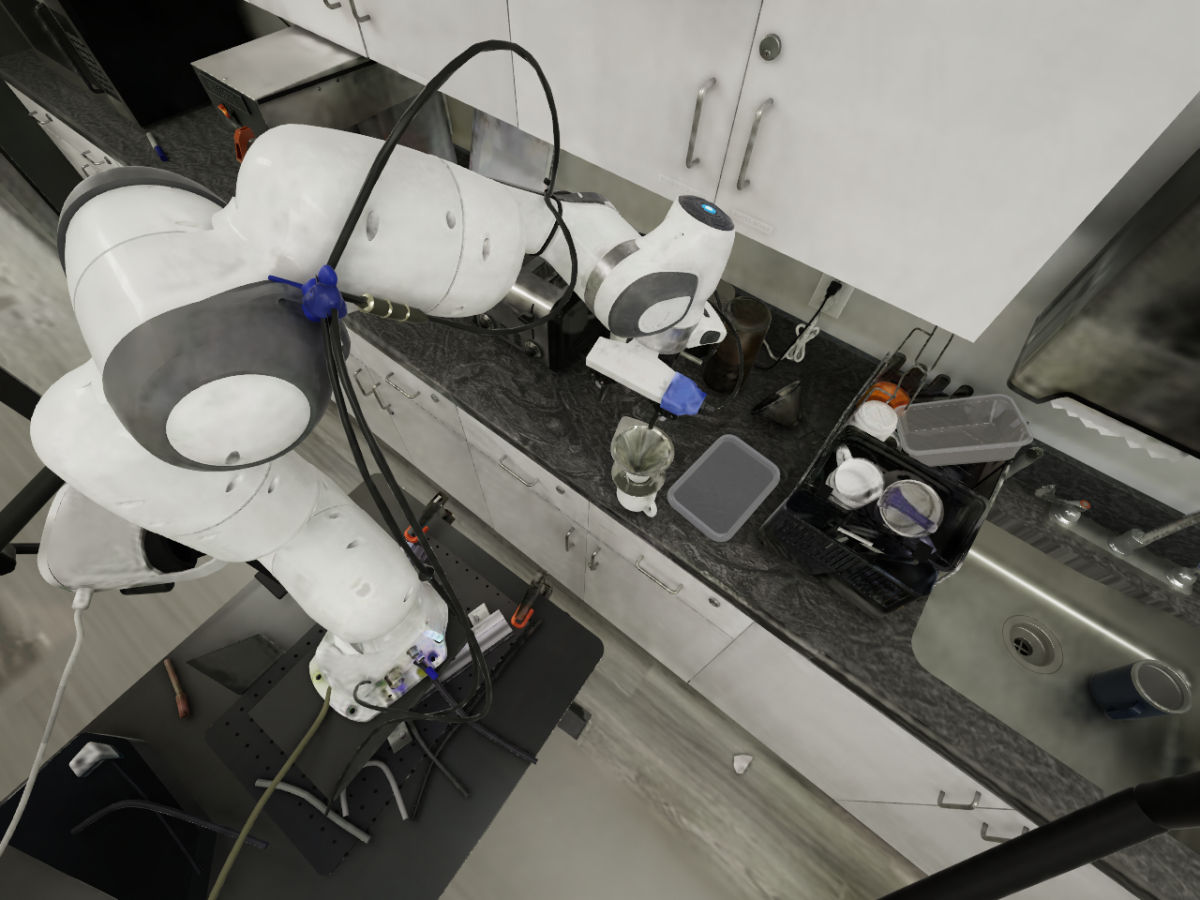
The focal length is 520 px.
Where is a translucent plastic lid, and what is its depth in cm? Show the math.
Position in the image: (738, 469)
Edge pixels: (695, 461), (753, 511)
Size in pixels = sqrt((753 - 695)^2 + (511 - 461)^2) = 77 px
Real size: about 15.1 cm
Distance from the camera = focal length * real size / size in pixels = 520 * 15.1 / 77 = 102.0 cm
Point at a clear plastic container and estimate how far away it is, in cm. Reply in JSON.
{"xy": [923, 425], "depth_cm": 101.1}
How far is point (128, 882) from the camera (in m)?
0.70
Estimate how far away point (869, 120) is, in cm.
58.6
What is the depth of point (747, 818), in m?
1.49
